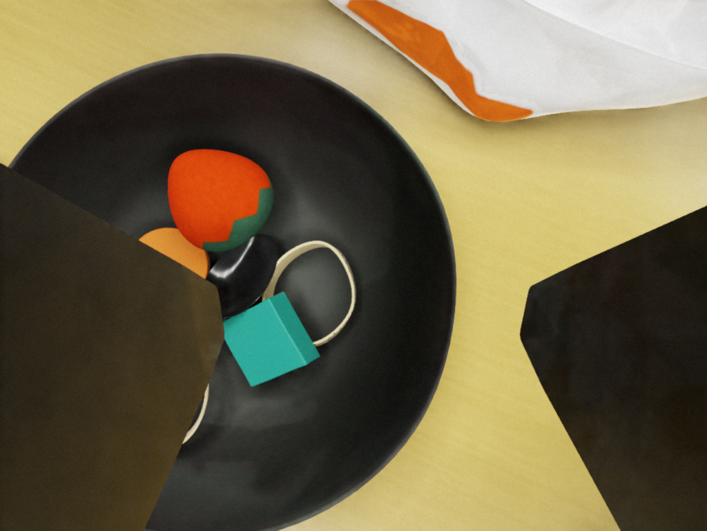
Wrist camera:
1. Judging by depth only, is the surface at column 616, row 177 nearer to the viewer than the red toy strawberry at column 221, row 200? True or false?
False.
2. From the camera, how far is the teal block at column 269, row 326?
Roughly 210 millimetres.
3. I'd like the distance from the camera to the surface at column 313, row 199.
Roughly 236 millimetres.
